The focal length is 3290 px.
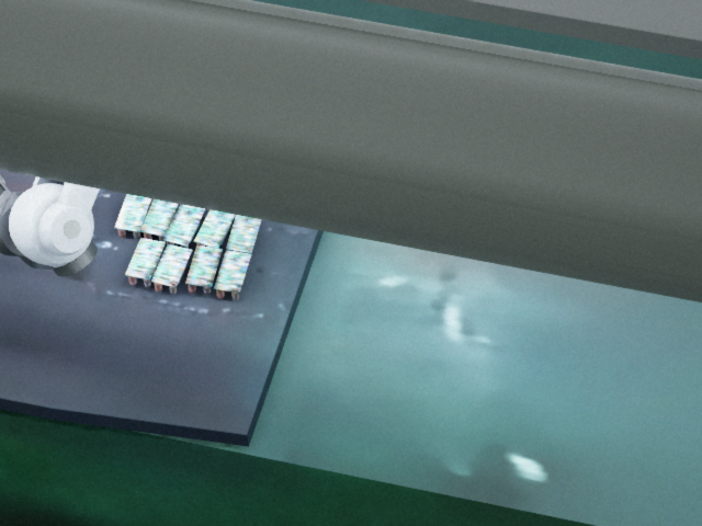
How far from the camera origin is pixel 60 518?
3.935 m

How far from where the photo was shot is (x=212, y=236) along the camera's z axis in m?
4.122

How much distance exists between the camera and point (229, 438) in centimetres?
397.9

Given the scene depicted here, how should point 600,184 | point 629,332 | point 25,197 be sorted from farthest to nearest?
point 629,332, point 25,197, point 600,184

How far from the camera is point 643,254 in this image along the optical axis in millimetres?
2929

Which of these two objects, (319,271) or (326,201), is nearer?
(326,201)

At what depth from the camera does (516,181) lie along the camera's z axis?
9.611 feet

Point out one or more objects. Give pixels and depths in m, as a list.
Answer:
- teal circuit board (208, 255): 4.103 m

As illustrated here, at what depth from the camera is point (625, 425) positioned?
3.978 m

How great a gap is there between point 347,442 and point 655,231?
1131mm

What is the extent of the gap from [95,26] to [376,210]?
310mm

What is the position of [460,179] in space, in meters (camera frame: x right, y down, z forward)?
(0.097, -0.075, 2.941)

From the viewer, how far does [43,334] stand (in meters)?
4.070

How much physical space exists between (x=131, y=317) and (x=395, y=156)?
3.882ft

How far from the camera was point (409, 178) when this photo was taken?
9.688ft

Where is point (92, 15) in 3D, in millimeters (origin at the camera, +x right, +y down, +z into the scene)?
(-237, -227, 3024)

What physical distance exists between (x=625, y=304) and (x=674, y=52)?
830 millimetres
